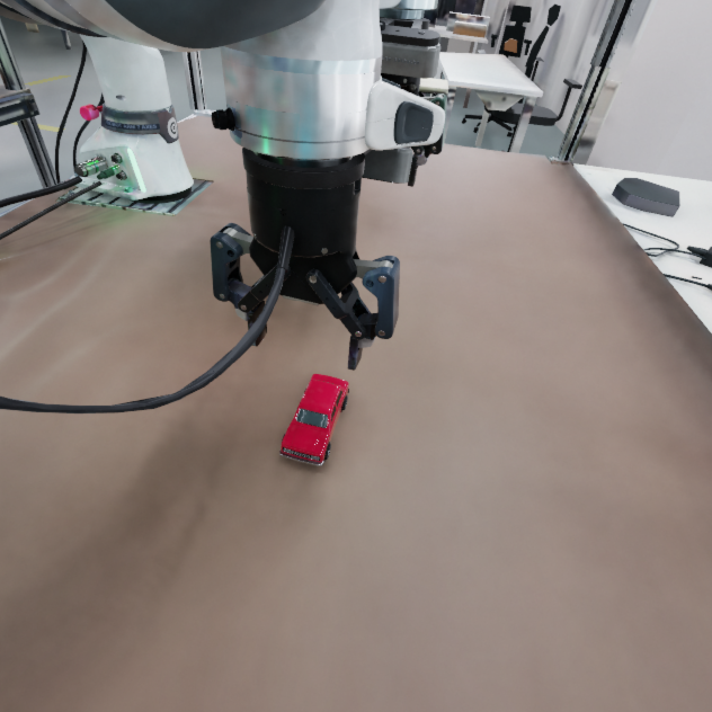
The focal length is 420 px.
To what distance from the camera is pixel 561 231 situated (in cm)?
90.6

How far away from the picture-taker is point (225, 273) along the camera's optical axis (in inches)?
13.04

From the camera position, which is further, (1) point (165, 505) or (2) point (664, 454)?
(2) point (664, 454)

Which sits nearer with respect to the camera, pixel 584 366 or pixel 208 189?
pixel 584 366

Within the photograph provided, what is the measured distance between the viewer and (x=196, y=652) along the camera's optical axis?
296 mm

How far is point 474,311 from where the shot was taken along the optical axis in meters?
0.646

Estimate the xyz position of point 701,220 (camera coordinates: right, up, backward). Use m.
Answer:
(0.883, 0.347, -1.073)

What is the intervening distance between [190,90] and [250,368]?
1.211 m

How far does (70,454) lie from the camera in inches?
15.81

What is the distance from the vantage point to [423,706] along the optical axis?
0.286 meters

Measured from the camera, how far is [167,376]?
1.598 ft

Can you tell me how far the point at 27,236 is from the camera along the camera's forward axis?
689 mm

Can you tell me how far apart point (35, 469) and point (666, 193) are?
1439 mm

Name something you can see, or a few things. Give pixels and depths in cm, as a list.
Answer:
- black case [651,195]: 108.9 cm
- red toy car [314,434]: 41.5 cm

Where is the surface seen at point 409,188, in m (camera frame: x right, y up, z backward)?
(0.130, 0.404, -1.013)

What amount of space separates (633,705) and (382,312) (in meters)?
0.330

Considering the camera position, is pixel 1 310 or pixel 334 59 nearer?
pixel 334 59

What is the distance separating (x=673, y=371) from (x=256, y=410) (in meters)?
0.563
